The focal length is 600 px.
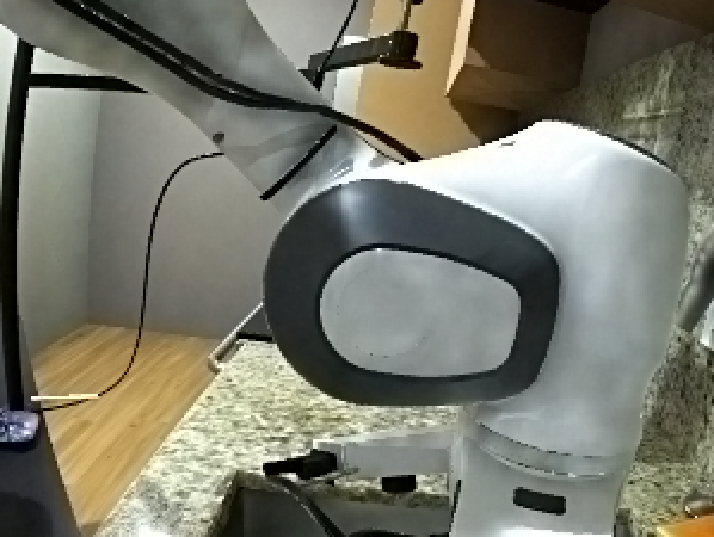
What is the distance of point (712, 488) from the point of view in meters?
0.568

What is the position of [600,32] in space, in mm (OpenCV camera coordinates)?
(583, -625, 1378)

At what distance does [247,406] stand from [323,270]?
20.27 inches

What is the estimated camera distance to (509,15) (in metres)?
1.499

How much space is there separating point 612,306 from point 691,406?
57.0 centimetres

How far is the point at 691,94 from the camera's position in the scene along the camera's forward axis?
2.598 feet

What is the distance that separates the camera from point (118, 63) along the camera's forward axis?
0.274 metres

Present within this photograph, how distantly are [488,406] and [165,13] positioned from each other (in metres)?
0.232

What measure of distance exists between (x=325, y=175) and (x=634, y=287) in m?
0.178

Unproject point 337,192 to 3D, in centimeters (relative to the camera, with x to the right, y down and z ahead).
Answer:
(-0.7, -2.8, 21.9)

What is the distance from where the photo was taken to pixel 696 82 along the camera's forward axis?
30.67 inches

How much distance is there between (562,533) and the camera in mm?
200

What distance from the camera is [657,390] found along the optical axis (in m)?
0.764

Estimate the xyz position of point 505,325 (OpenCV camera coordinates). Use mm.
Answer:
(52, 20, 206)

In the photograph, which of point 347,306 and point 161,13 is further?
point 161,13

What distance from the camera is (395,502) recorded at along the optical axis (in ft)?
1.746

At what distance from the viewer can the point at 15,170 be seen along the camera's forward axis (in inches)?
30.24

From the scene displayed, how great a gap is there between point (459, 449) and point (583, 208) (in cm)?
11.7

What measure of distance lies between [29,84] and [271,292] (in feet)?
2.422
